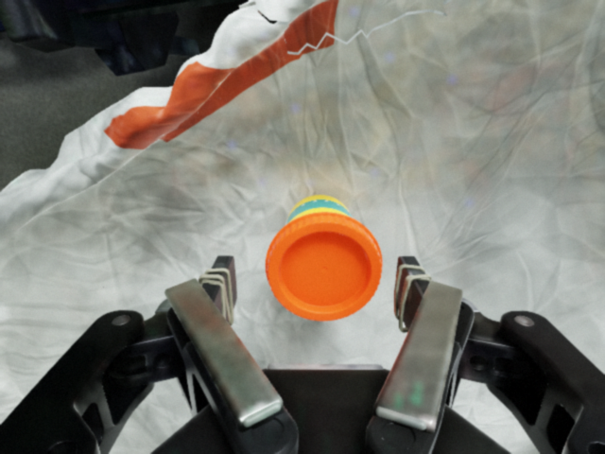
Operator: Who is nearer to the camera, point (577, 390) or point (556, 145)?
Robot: point (577, 390)
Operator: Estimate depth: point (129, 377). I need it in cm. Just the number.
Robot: 11.4
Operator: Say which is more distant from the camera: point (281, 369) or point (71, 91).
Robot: point (71, 91)
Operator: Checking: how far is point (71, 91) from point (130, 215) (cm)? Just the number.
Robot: 126.6
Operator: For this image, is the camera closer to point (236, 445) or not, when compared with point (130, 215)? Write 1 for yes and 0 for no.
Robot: 1
